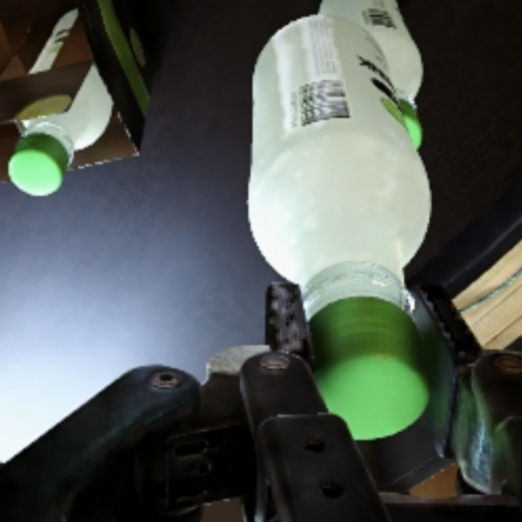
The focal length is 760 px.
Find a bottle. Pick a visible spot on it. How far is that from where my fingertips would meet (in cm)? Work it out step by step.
Where the fingertips would meet: at (351, 323), depth ≈ 17.3 cm
Bottle: at (316, 93), depth ≈ 21.1 cm
Forward = object depth − fingertip depth = 21.1 − 17.3 = 3.8 cm
Right of the fingertips ≈ -0.3 cm
Down from the fingertips ≈ -6.2 cm
Total distance = √(forward² + right² + down²) = √(3.8² + (-0.3)² + (-6.2)²) = 7.3 cm
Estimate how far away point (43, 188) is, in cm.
36.3
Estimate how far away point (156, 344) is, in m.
0.654
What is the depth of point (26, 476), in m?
0.099
